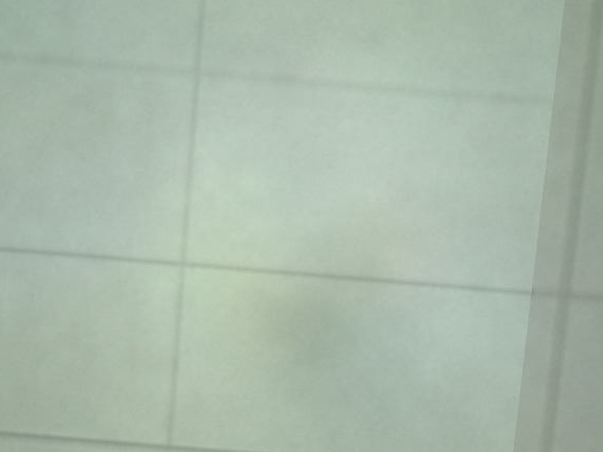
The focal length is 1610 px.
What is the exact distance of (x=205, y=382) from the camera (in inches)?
100.37

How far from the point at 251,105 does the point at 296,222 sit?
19.5 centimetres

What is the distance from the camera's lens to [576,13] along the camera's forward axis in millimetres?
2454

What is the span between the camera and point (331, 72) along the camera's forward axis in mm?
2466

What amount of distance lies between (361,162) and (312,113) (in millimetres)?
108

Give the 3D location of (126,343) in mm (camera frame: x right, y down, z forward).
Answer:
(-276, 185, 2537)

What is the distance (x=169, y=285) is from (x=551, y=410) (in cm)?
63.7

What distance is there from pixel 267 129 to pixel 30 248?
0.414 metres

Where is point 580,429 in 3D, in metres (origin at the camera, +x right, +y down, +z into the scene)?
(0.443, 0.323, 2.569)

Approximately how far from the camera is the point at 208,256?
98.99 inches

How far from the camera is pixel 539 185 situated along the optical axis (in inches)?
98.42

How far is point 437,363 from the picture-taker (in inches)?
100.31

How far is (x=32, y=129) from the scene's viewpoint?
2.477 m

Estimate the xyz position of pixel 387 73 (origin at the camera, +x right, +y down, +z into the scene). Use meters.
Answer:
(0.132, -0.233, 2.467)

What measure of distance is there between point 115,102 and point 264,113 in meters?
0.229

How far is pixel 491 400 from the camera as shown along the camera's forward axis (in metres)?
2.559

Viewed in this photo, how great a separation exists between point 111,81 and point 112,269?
29.4cm

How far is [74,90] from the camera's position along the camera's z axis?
2467 millimetres
